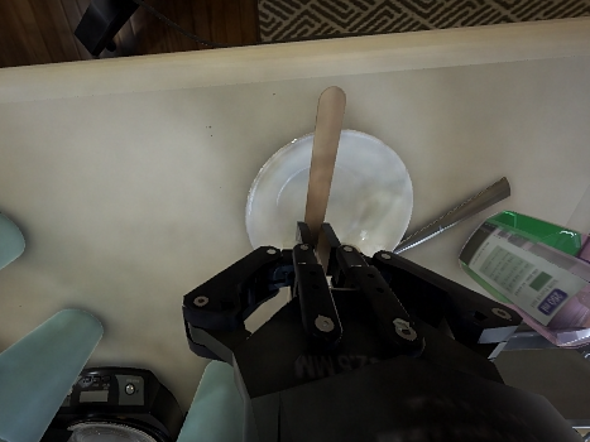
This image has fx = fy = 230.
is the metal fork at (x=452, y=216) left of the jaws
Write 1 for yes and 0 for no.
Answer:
0
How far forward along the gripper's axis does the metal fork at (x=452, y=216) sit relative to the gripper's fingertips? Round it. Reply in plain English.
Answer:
Ignoring sideways offset, the metal fork at (x=452, y=216) is ahead of the fingertips along the gripper's pointing direction by 5 centimetres.
